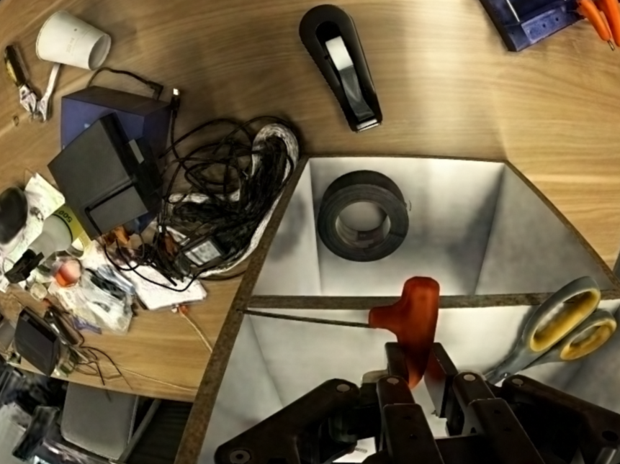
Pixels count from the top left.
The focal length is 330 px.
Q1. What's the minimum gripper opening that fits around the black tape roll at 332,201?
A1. 12.3 cm

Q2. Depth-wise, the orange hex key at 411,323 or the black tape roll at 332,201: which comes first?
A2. the orange hex key

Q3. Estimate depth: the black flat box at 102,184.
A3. 36.2 cm

